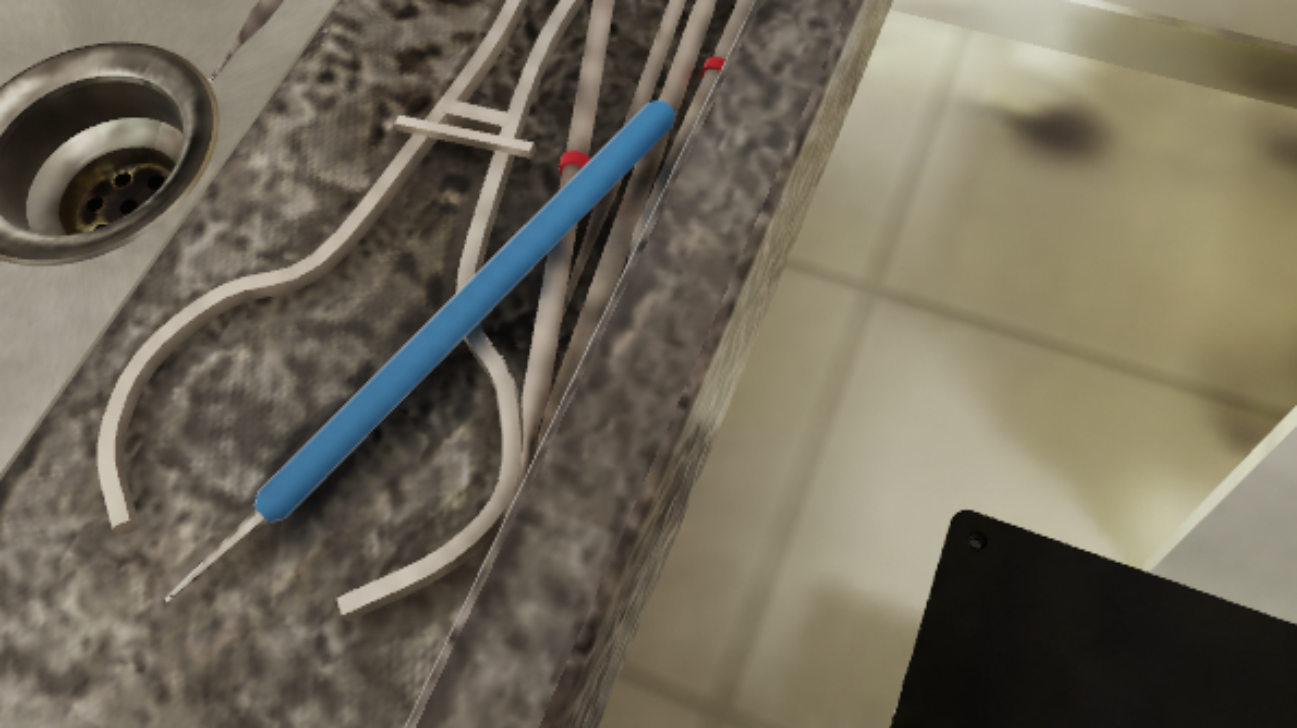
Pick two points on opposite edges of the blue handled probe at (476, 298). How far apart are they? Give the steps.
True size ≈ 12.1 cm
Opposite edges: (198, 577), (668, 107)
Size in the image = √((668 - 198)² + (577 - 107)²) = 665 px
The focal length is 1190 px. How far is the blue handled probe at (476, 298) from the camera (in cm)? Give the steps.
Depth = focal length × true size / size in the image = 1190 × 12.1 / 665 = 21.7 cm
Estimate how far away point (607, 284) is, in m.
0.226
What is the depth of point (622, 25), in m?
0.267
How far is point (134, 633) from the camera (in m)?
0.204
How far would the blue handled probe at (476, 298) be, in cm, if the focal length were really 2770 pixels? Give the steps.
Depth = focal length × true size / size in the image = 2770 × 12.1 / 665 = 50.4 cm
